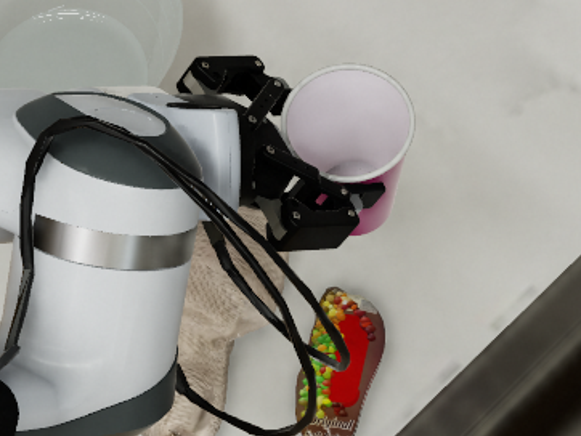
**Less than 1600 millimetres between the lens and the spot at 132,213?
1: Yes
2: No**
1: Yes

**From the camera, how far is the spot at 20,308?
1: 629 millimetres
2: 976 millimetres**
2: 976 millimetres

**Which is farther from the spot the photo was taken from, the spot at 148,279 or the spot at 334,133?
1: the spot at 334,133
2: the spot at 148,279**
1: the spot at 334,133

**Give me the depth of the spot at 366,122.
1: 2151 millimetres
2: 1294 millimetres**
2: 1294 millimetres

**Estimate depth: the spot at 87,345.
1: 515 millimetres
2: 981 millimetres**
2: 981 millimetres

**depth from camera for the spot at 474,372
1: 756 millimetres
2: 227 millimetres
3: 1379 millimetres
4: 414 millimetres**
3: 1379 millimetres

